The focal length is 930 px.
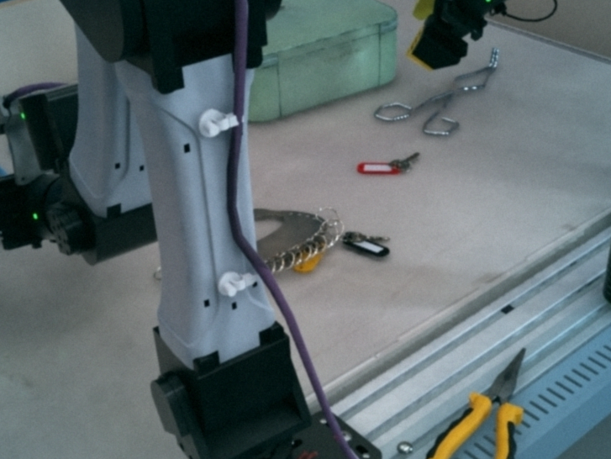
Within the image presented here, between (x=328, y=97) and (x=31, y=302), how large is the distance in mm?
496

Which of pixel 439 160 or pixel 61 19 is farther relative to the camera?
pixel 61 19

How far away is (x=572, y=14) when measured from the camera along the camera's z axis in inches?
55.06

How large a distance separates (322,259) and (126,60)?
0.475 meters

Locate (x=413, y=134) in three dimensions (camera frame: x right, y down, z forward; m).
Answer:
(0.133, -0.116, 1.136)

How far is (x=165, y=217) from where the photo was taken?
1.749ft

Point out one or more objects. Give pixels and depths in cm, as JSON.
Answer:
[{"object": "key", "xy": [373, 248], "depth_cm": 92.9}, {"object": "silver metal keyring", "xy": [308, 231], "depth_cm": 94.7}]

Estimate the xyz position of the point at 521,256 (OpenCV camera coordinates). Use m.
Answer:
(0.214, 0.027, 0.917)

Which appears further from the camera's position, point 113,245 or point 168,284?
point 113,245

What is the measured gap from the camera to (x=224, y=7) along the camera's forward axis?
1.521ft

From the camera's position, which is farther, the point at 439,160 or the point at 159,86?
the point at 439,160

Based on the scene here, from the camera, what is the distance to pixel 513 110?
118.1 centimetres

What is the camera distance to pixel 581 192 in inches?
39.82

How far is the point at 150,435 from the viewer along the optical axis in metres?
0.735

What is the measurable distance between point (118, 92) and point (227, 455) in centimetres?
23.9

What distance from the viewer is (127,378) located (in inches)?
31.15

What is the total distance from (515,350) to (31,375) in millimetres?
418

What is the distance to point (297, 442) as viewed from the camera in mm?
705
